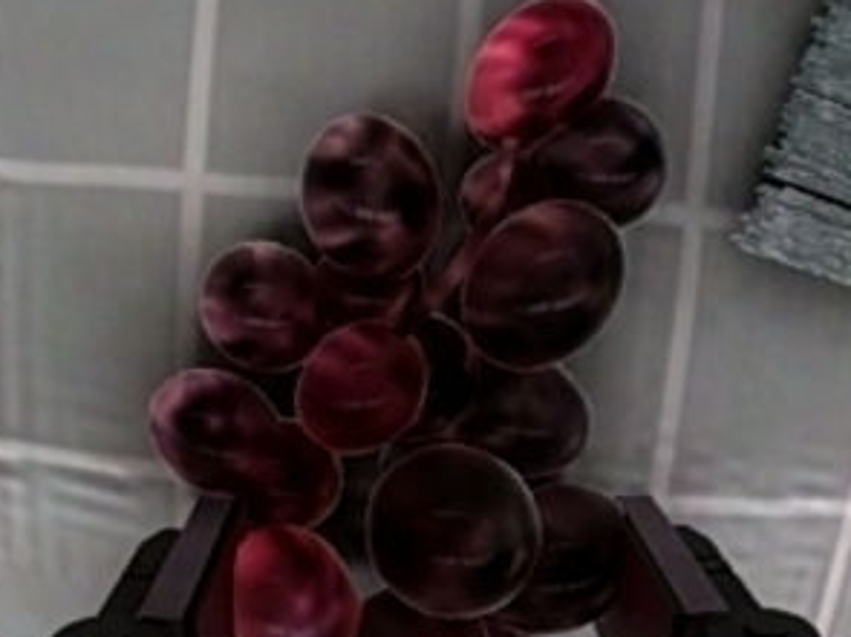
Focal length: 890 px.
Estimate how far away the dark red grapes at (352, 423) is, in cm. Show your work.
Actual span ≈ 6.0 cm
Opposite edges: (150, 400), (582, 450)
Span in the image = √((582 − 150)² + (450 − 400)²) = 435 px
Distance from the camera = focal length × actual span / span in the image = 890 × 6.0 / 435 = 12.3 cm
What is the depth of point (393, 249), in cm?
11.2
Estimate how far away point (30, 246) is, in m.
0.134
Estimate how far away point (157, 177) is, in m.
0.132
